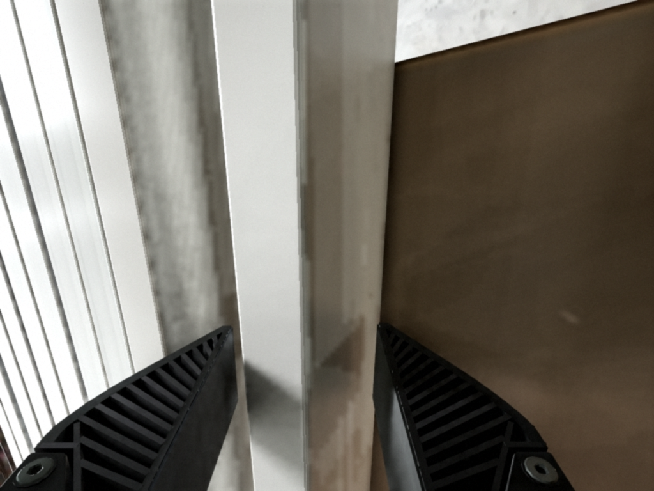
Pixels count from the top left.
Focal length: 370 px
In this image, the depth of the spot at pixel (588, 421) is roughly 3.9 inches.
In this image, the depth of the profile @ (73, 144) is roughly 4.2 inches.
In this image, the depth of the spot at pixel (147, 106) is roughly 3.8 inches.
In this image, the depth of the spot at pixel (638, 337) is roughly 3.5 inches.
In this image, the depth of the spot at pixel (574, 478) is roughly 4.2 inches.
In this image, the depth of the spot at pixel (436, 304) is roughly 4.4 inches.
